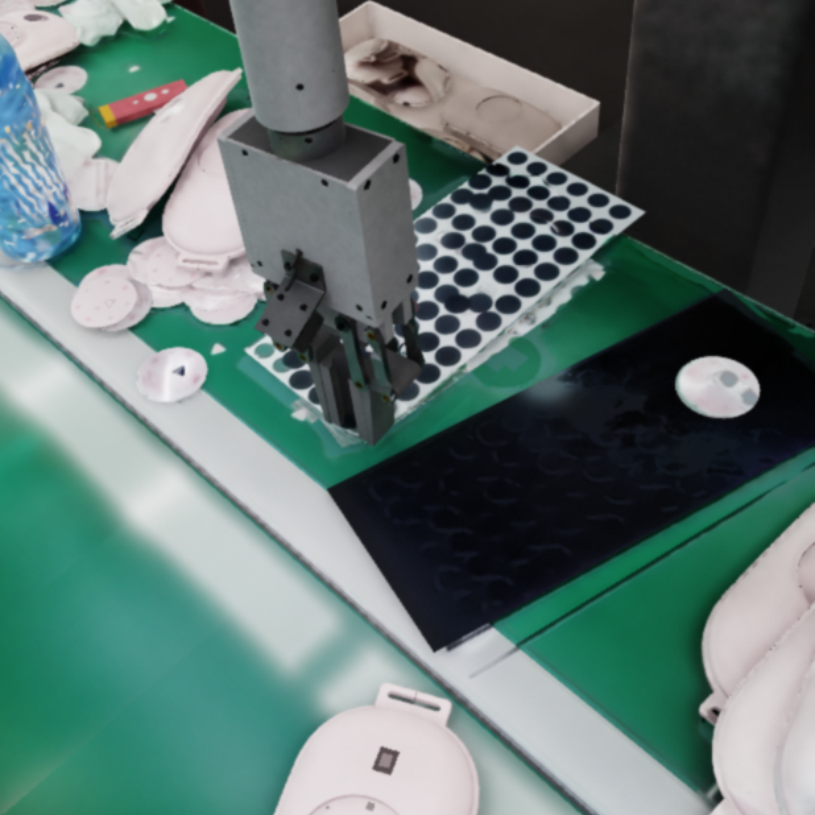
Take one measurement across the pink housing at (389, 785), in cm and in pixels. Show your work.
Actual span ≈ 9.7 cm
Edges: (285, 785), (478, 785)
Span in the image = 478 − 285 = 193 px
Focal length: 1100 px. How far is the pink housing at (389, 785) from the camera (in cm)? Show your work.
Depth = focal length × actual span / span in the image = 1100 × 9.7 / 193 = 55.3 cm
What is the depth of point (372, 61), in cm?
152.2
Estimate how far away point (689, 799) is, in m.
0.540
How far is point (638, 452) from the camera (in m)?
0.670
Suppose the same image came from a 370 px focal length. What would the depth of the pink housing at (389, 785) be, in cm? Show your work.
Depth = focal length × actual span / span in the image = 370 × 9.7 / 193 = 18.6 cm
